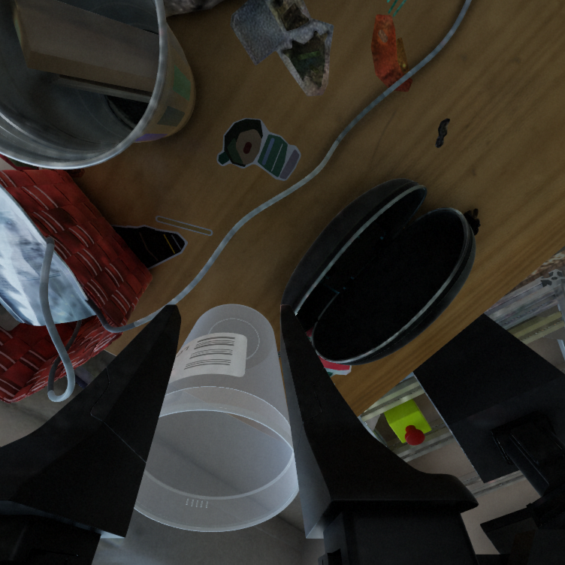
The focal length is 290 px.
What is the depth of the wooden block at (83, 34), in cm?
13.6
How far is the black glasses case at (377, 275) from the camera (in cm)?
24.3
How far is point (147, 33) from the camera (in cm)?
15.8
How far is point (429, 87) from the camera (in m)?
0.213
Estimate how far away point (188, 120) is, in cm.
21.9
